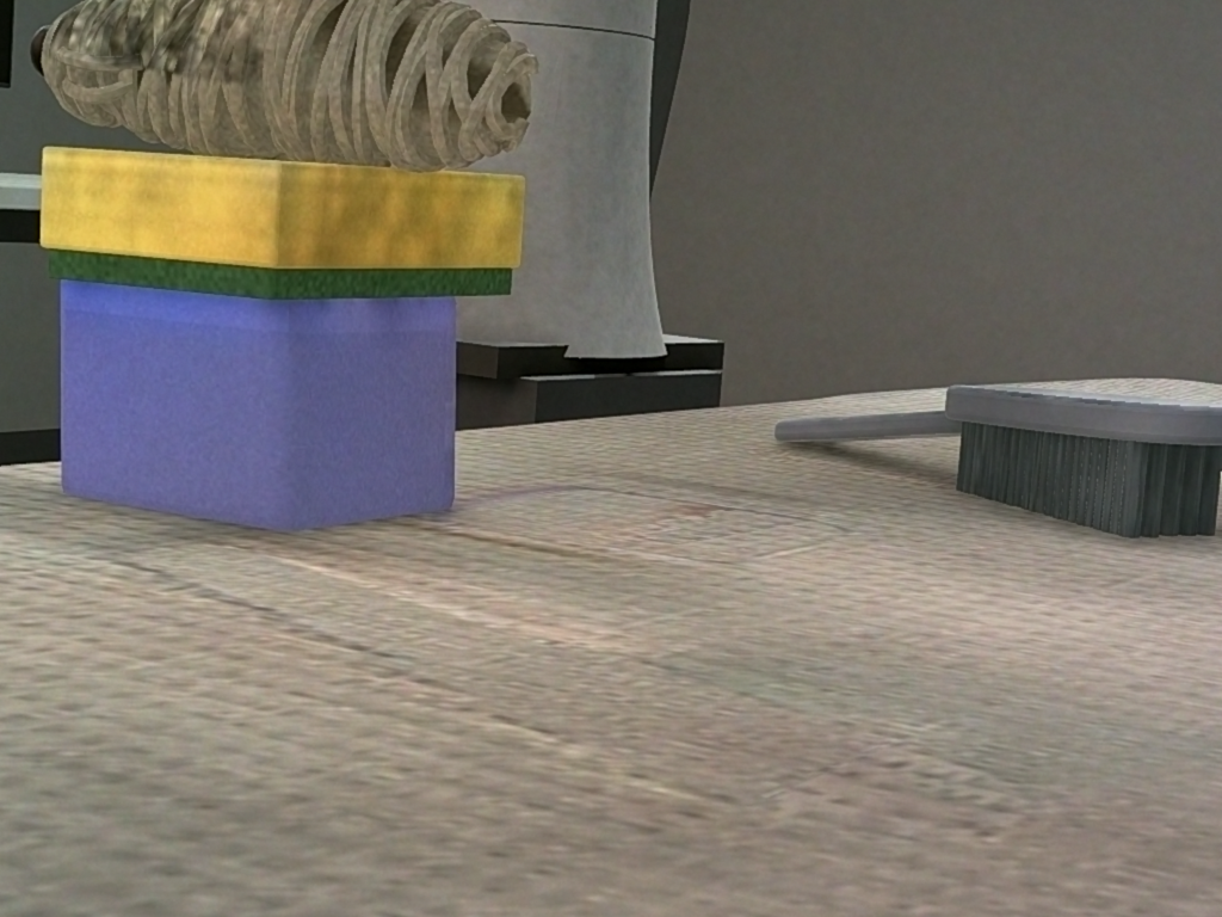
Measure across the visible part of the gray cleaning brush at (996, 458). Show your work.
Real span ≈ 3.3 cm
Opposite edges: (993, 500), (1003, 387)
Span in the image = √((1003 − 993)² + (500 − 387)²) = 113 px
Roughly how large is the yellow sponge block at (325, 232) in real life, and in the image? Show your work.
Real span ≈ 11.8 cm
Opposite edges: (40, 215), (521, 245)
Span in the image = √((521 − 40)² + (245 − 215)²) = 482 px
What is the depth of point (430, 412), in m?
0.563
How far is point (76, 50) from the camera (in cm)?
56.8
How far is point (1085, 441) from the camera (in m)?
0.628
